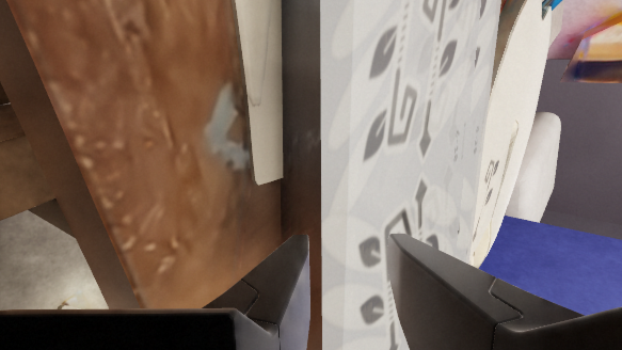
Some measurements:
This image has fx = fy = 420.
Question: Which is the more faraway one, point x=125, y=192 or point x=591, y=240?
Answer: point x=591, y=240

Question: When you look at this picture and think about how far things are from the camera, which would you say is nearer, point x=256, y=72 or point x=153, y=232?
Answer: point x=153, y=232

Question: Now find how far point x=125, y=192 is from point x=256, y=72. Give it in mm. Digits only.
Answer: 66

Question: Of point x=56, y=63 and point x=169, y=235, which sits deeper in the scene?
Answer: point x=169, y=235

